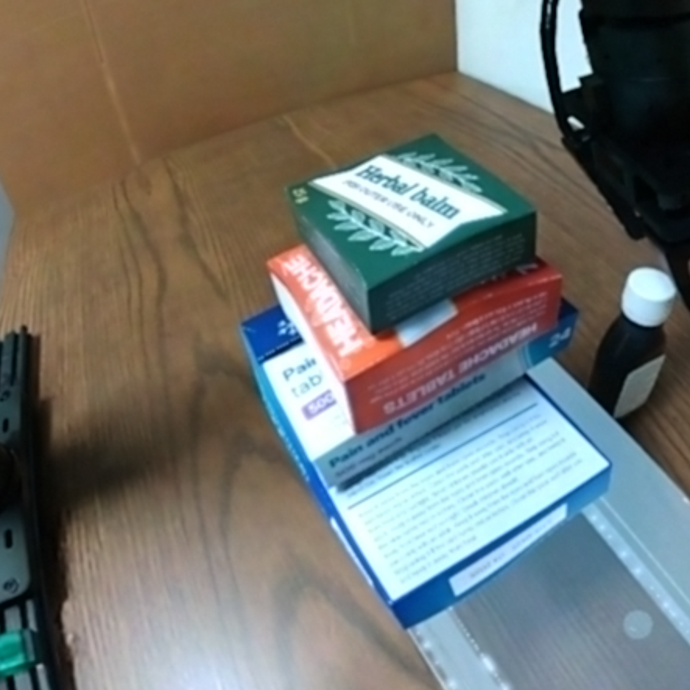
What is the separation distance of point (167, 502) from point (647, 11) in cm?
38.3

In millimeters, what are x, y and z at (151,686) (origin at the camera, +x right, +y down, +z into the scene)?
(-118, 196, 262)

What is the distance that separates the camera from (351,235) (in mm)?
159

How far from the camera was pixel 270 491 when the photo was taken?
13.71 inches

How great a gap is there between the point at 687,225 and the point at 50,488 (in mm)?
442

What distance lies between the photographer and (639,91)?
0.176 m

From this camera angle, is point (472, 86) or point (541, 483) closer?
point (541, 483)

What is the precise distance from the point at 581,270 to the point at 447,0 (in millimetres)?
629

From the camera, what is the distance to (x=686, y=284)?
8.74 inches

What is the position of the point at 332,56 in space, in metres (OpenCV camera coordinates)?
(-0.029, -0.465, 0.796)

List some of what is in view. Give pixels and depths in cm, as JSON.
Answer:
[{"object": "clear plastic container", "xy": [601, 670], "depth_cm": 15.6}, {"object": "dark green small box", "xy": [397, 221], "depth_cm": 15.9}, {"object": "black bottle", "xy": [628, 348], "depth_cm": 29.2}]

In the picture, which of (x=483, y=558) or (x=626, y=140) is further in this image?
(x=626, y=140)

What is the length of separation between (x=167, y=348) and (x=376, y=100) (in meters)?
0.569

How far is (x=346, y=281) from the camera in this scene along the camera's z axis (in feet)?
0.546

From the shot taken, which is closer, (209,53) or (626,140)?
(626,140)

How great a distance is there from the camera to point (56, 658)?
0.274m

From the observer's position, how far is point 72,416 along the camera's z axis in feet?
1.386

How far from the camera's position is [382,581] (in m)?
0.173
